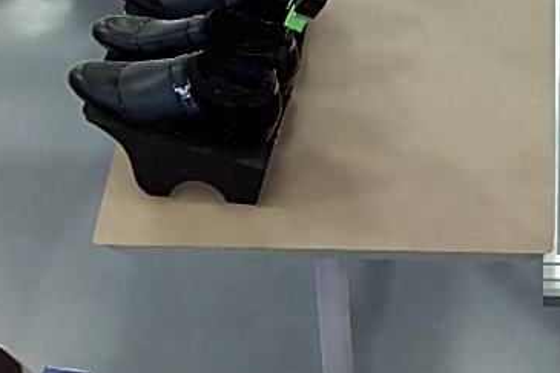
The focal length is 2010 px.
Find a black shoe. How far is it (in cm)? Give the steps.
Pixel: (243, 108)
Endpoints: (67, 75), (282, 108)
Size in the image = sqrt((282 - 67)^2 + (108 - 75)^2) = 218 px
Physical size: about 28.1 cm
Depth = focal length * physical size / size in the image = 2010 * 28.1 / 218 = 259.1 cm
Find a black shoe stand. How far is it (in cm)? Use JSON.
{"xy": [189, 158], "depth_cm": 261.6}
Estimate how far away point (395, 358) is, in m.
3.646
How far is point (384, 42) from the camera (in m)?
2.911
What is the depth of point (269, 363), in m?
3.640
